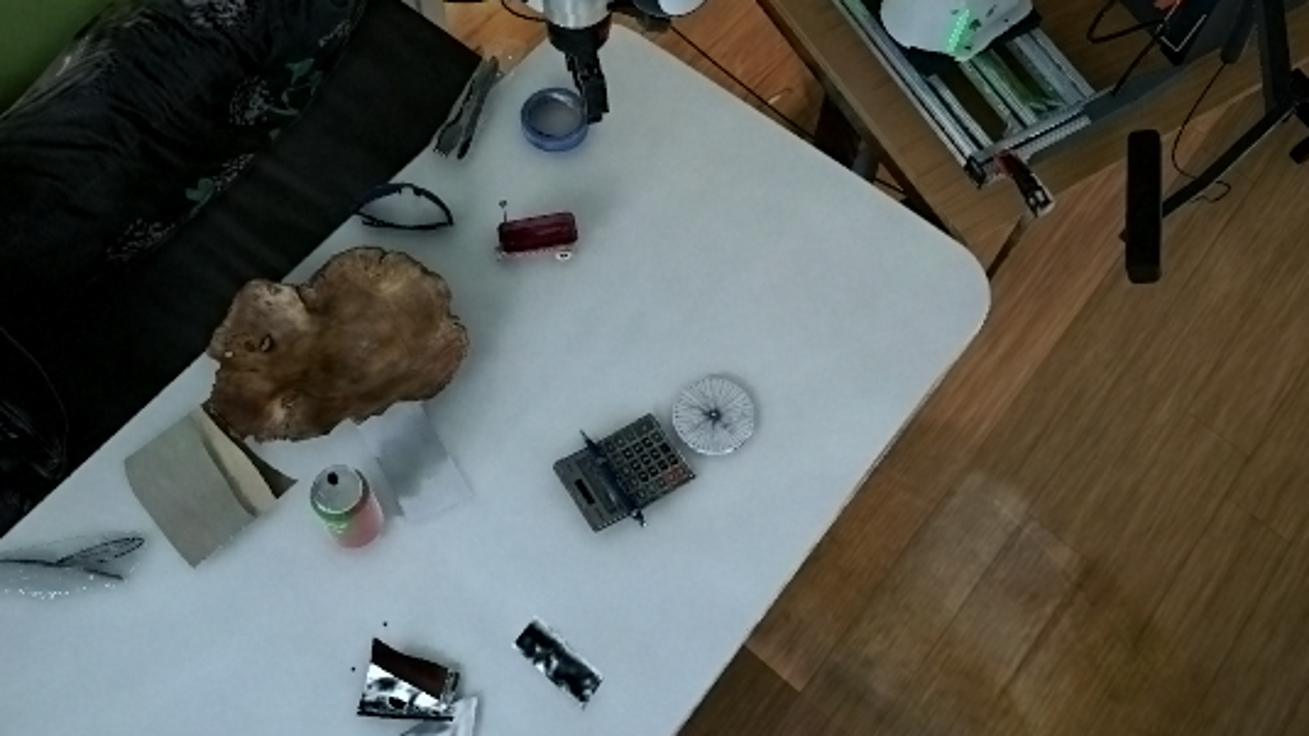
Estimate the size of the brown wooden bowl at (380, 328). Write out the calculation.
Real size ≈ 29.1 cm
Edge pixels: (215, 380), (449, 307)
Apparent size = √((449 - 215)² + (380 - 307)²) = 245 px
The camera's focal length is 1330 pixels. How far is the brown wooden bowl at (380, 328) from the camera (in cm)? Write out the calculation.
Distance from the camera = focal length · real size / apparent size = 1330 · 29.1 / 245 = 158.0 cm
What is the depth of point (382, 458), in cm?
162.5
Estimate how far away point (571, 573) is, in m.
1.572
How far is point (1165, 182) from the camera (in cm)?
278.9
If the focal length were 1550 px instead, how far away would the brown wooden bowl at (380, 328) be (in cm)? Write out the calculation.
Distance from the camera = focal length · real size / apparent size = 1550 · 29.1 / 245 = 184.1 cm
